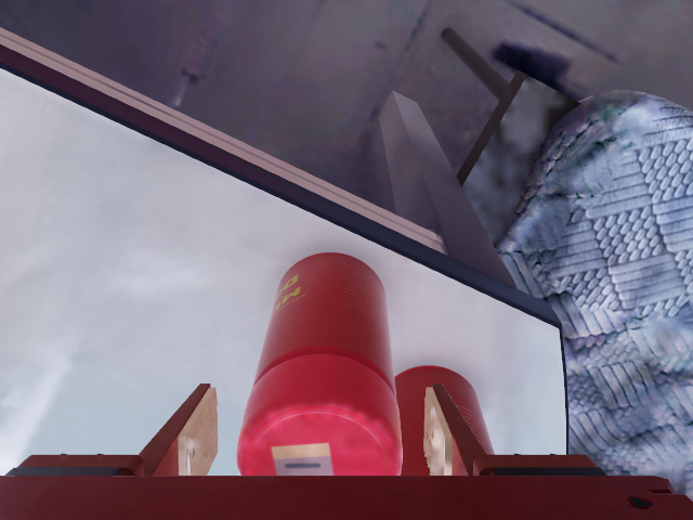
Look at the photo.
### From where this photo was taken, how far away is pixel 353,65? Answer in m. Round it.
0.95 m

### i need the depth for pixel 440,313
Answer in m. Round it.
0.27 m

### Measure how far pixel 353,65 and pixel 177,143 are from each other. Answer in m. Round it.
0.75 m

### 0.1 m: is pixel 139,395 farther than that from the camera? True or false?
true

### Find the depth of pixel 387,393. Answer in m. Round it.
0.18 m

